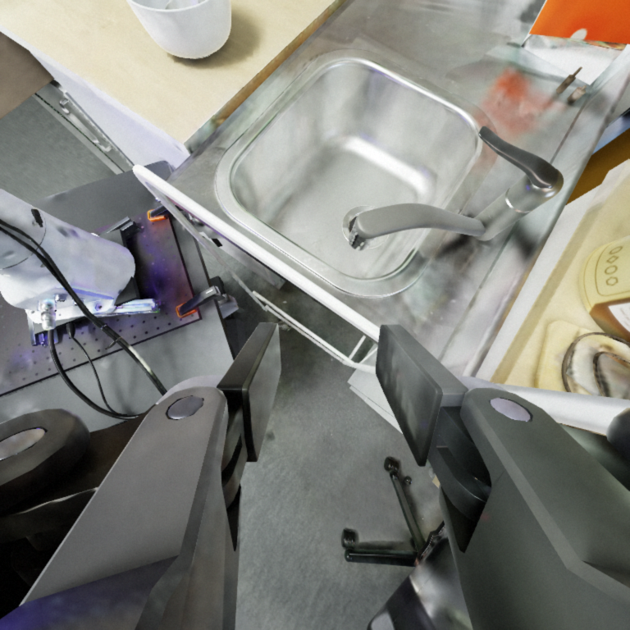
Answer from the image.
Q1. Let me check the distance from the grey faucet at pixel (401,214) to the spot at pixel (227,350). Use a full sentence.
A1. The grey faucet at pixel (401,214) and the spot at pixel (227,350) are 0.416 m apart.

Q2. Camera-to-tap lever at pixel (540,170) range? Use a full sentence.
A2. The z-distance from the camera to the tap lever at pixel (540,170) is 0.238 m.

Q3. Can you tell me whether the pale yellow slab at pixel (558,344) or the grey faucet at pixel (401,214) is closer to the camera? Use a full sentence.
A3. Between the pale yellow slab at pixel (558,344) and the grey faucet at pixel (401,214), the one that comes first in depth is the grey faucet.

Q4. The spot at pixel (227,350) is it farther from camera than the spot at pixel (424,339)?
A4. yes

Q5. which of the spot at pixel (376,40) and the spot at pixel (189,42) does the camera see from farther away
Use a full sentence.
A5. As for the spot at pixel (376,40) and the spot at pixel (189,42), the farther away is the spot at pixel (376,40).

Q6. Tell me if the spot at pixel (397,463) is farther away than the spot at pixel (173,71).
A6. yes

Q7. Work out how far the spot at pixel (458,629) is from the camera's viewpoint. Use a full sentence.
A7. The spot at pixel (458,629) lies at roughly 0.598 m from the camera.

